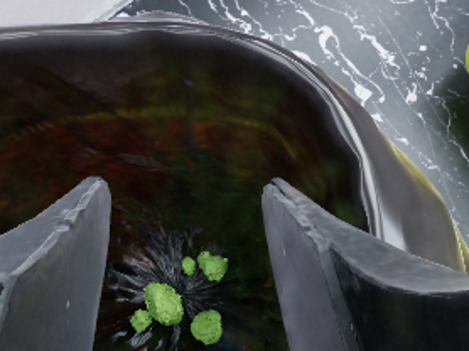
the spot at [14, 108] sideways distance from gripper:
10.2 centimetres left
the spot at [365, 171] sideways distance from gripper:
6.5 centimetres right
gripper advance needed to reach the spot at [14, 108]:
11.4 centimetres
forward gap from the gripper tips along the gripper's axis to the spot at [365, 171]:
2.8 centimetres
